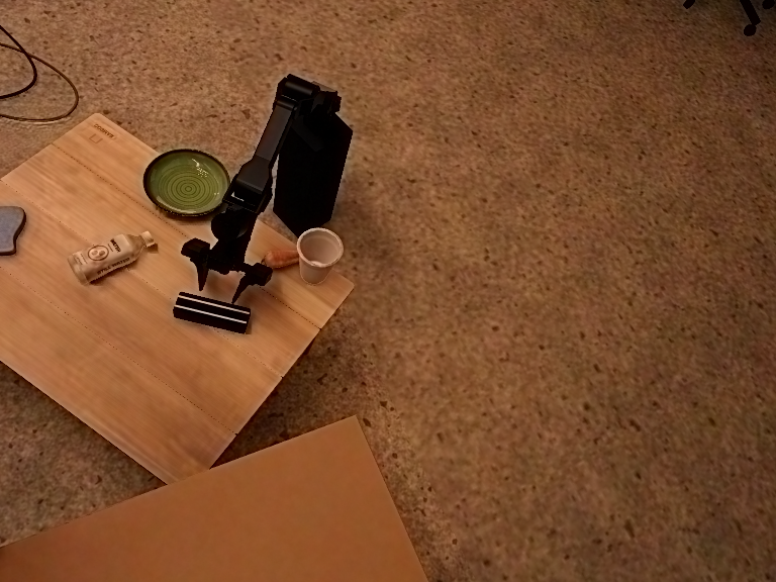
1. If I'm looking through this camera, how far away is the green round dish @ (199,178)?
I'd say 4.9 feet.
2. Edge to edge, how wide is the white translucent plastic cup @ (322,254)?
Roughly 0.3 feet.
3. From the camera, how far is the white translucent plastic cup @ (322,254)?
That's 4.7 feet.
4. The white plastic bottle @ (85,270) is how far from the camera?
About 4.2 feet from the camera.
